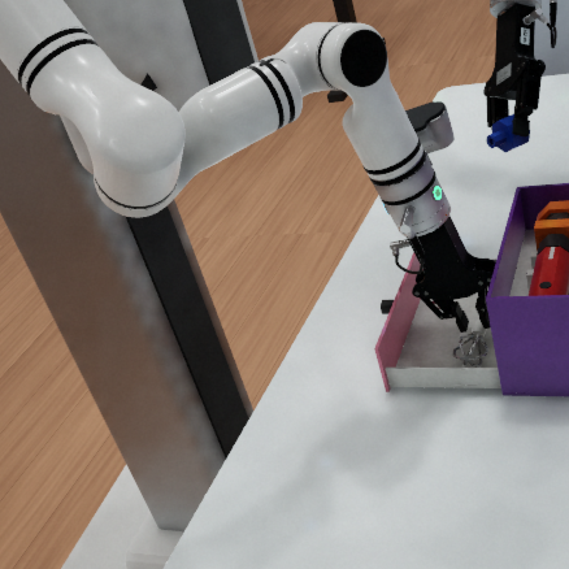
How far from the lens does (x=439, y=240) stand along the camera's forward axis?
873 mm

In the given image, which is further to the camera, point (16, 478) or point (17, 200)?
point (16, 478)

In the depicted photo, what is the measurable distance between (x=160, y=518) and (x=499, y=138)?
2.709 ft

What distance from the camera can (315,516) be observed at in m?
0.817

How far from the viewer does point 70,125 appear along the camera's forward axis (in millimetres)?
988

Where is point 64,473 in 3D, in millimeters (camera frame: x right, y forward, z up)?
(-543, 2171, -467)

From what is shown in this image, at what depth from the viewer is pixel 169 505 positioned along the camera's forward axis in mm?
1381

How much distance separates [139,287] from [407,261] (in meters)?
0.348

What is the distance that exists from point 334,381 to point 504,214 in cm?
37.1

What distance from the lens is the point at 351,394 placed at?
0.952m

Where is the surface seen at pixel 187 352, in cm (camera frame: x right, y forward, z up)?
(-13.5, 123.5, -9.6)

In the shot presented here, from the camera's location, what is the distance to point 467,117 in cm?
147.5

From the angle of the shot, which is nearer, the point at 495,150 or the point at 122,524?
the point at 495,150

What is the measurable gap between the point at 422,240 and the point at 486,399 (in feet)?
0.569

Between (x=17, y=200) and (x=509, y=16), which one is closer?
(x=509, y=16)

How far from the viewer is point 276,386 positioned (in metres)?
1.000

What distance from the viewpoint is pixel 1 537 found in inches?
80.18
